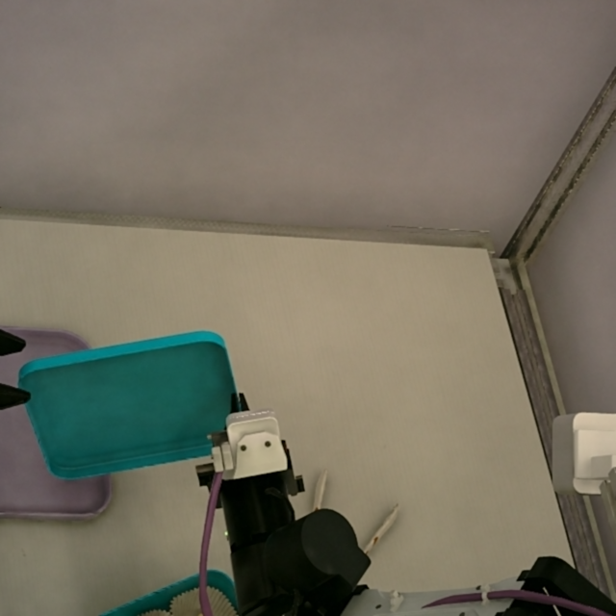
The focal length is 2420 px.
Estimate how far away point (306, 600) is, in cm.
201.3
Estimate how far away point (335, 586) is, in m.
1.97
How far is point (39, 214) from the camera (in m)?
2.55
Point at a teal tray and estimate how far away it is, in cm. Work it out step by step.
Pixel: (145, 383)
Opposite edges: (31, 423), (235, 387)
Size in the image = √((235 - 31)² + (423 - 387)²) = 207 px
Real size ≈ 18.4 cm
Distance = focal length × real size / size in the image = 2420 × 18.4 / 207 = 215.1 cm
